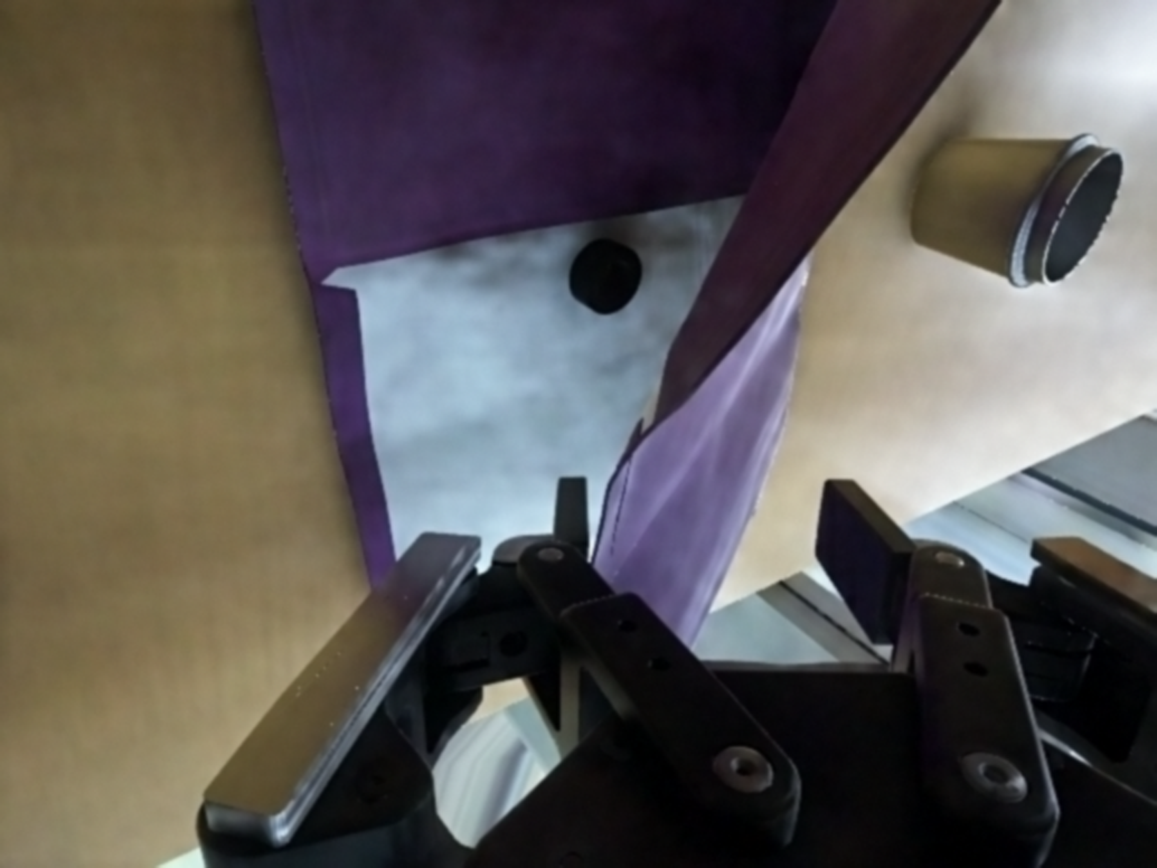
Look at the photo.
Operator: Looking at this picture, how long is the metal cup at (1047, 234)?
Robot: 93 mm
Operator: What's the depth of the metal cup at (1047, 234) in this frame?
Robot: 308 mm
